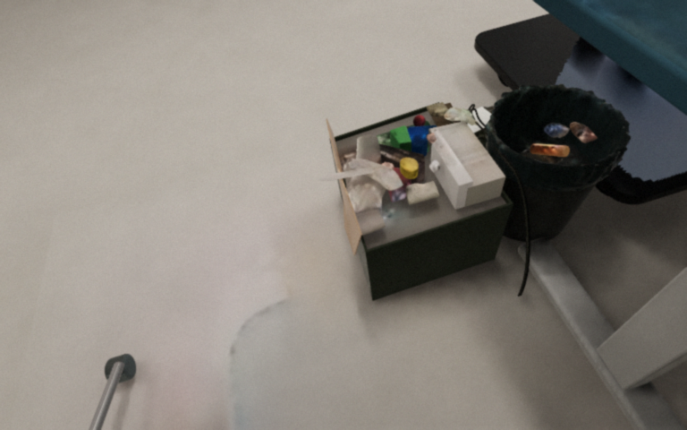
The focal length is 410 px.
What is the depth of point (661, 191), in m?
0.87
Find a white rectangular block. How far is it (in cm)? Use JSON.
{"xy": [447, 159], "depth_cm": 79.2}
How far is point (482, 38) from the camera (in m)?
1.28
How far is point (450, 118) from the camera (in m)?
0.87
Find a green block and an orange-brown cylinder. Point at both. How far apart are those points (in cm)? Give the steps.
Green block: pixel (403, 138), depth ≈ 86.9 cm
Orange-brown cylinder: pixel (548, 150), depth ≈ 84.0 cm
Difference across the image ≈ 29.5 cm
Depth difference = 86.9 − 84.0 = 2.9 cm
Straight-line distance = √(difference across the image² + depth difference²) = √(29.5² + 2.9²) = 29.6 cm
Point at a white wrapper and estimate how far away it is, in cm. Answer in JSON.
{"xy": [391, 179], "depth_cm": 78.7}
